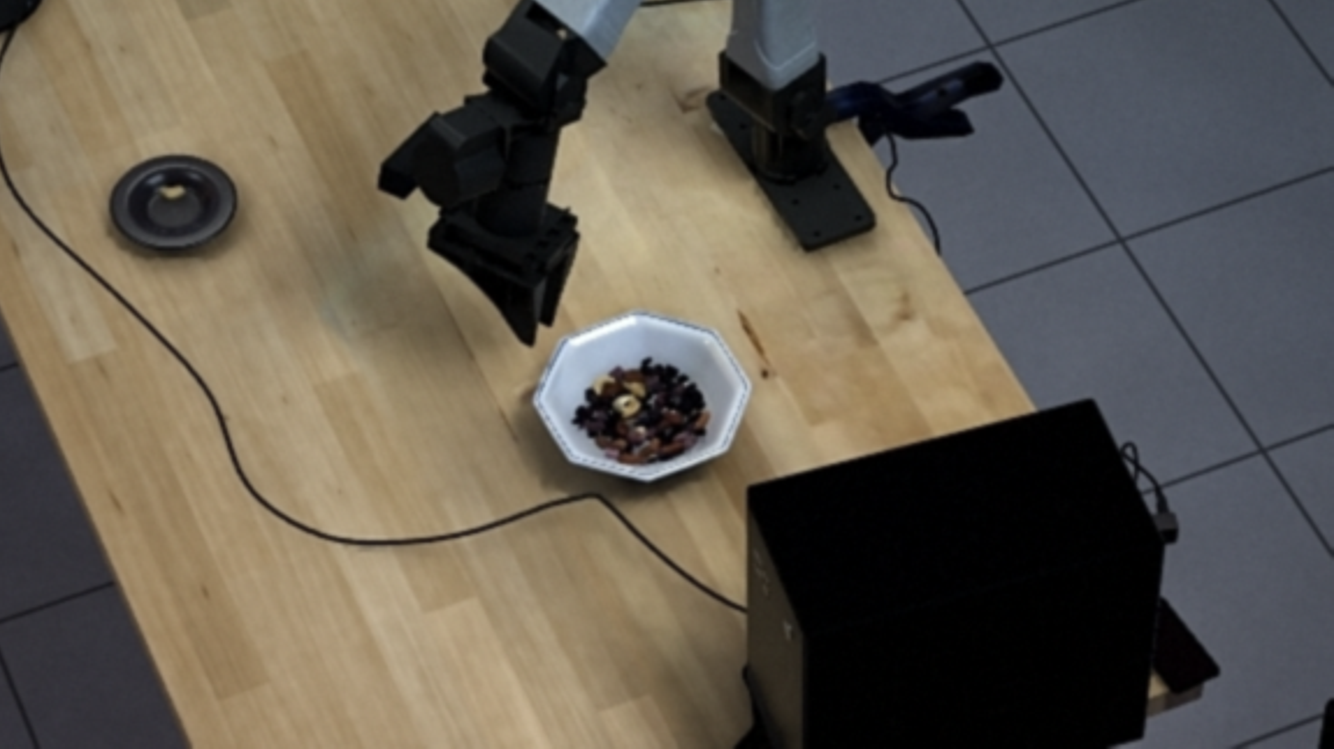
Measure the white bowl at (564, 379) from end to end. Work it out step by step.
Physical span: about 16.8 cm
Edges: (545, 369), (740, 422)
Apparent span = sqrt((740 - 545)^2 + (422 - 369)^2) = 202 px
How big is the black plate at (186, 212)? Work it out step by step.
Physical span: about 11.0 cm
Edges: (109, 202), (236, 202)
Apparent span = 236 - 109 = 127 px
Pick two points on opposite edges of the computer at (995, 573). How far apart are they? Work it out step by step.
Physical span: about 30.5 cm
Edges: (747, 573), (1161, 573)
Apparent span = 1161 - 747 = 414 px
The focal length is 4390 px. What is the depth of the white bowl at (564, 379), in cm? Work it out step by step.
Depth = focal length * physical span / apparent span = 4390 * 16.8 / 202 = 365.1 cm
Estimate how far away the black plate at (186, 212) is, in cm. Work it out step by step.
Depth = focal length * physical span / apparent span = 4390 * 11.0 / 127 = 380.2 cm
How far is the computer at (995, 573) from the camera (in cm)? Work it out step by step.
Depth = focal length * physical span / apparent span = 4390 * 30.5 / 414 = 323.4 cm
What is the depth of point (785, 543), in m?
3.211
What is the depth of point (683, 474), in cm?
357.9
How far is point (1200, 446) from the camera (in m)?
4.544
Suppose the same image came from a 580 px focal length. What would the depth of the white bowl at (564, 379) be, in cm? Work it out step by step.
Depth = focal length * physical span / apparent span = 580 * 16.8 / 202 = 48.2 cm
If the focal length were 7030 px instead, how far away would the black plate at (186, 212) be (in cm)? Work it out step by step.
Depth = focal length * physical span / apparent span = 7030 * 11.0 / 127 = 608.9 cm
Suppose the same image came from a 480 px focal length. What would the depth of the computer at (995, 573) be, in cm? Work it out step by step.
Depth = focal length * physical span / apparent span = 480 * 30.5 / 414 = 35.4 cm
